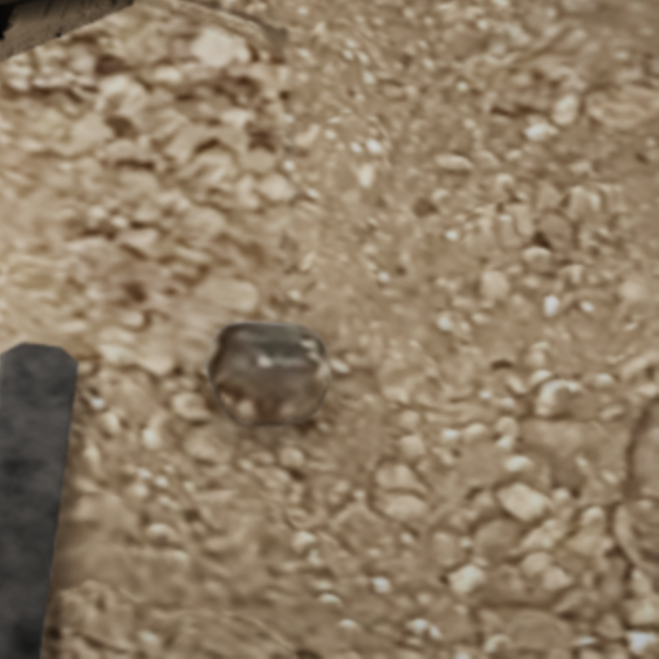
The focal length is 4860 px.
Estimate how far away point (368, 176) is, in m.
0.773
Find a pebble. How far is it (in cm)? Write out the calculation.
Position in the image: (257, 361)
Edge pixels: (208, 374), (328, 374)
Apparent size = 328 - 208 = 120 px
True size ≈ 1.8 cm
Depth = focal length × true size / apparent size = 4860 × 1.8 / 120 = 72.9 cm
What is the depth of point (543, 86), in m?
0.794
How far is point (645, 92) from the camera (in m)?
0.792
